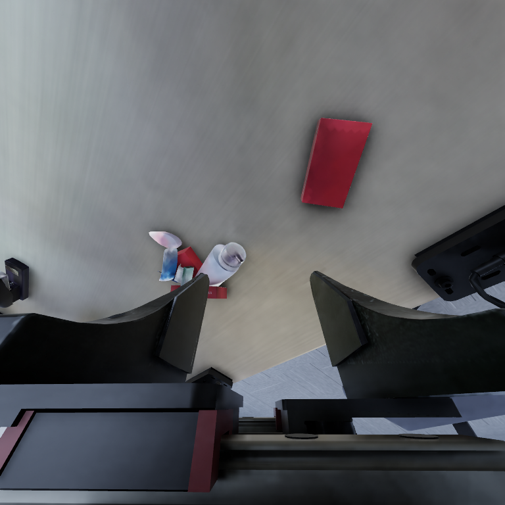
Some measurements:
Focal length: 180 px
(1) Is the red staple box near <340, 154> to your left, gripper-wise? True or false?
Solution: False
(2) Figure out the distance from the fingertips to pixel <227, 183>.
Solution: 113 mm
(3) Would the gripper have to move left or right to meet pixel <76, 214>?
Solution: Left
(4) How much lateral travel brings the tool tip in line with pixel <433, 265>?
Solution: Right: 184 mm
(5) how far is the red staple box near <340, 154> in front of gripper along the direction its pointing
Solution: 83 mm
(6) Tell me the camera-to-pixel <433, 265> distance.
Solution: 190 mm
